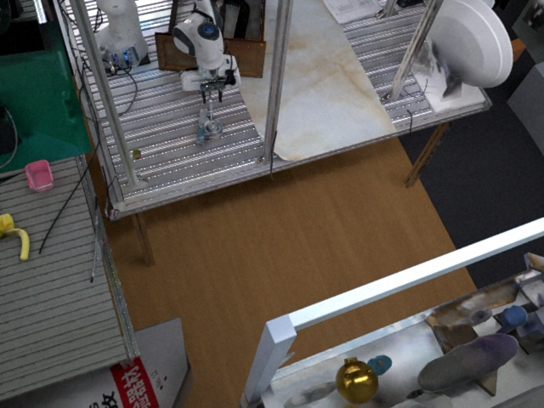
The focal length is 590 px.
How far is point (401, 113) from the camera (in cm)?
224.4
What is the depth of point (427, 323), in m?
2.006
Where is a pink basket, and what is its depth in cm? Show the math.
Position in the image: (42, 167)
Endpoints: (28, 179), (51, 173)
Size in pixels = sqrt((51 - 28)**2 + (179 - 173)**2) = 24 px
Physical size ~ 7.9 cm
Depth = focal length * physical size / size in pixels = 590 * 7.9 / 24 = 194.2 cm
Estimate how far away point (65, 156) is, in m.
2.084
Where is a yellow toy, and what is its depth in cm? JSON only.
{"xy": [7, 232], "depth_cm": 192.3}
